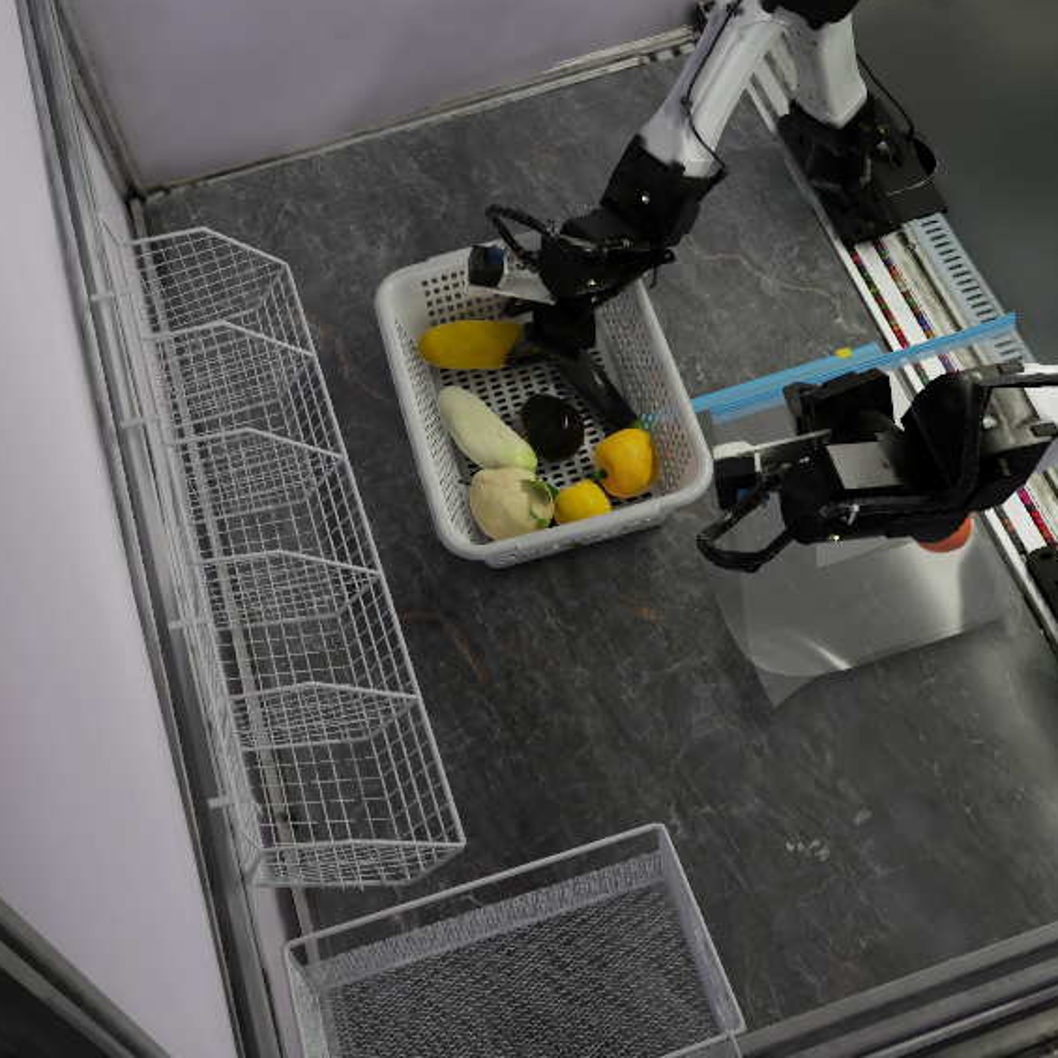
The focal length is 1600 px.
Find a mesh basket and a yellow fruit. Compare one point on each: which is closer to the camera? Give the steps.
Mesh basket: at (706, 955), depth: about 102.0 cm
Yellow fruit: at (626, 465), depth: about 156.1 cm
Comparison: 102.0 < 156.1
Closer: mesh basket
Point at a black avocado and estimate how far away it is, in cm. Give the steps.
Location: (558, 424)
Edge pixels: (525, 400), (577, 452)
Size in the image = sqrt((577 - 525)^2 + (452 - 400)^2) = 74 px
Real size: about 7.7 cm
Distance = focal length * real size / size in the image = 1600 * 7.7 / 74 = 166.5 cm
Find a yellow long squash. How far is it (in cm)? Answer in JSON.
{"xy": [465, 351], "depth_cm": 166.9}
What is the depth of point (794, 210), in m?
1.81
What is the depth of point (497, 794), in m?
1.45
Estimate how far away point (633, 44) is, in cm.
203.9
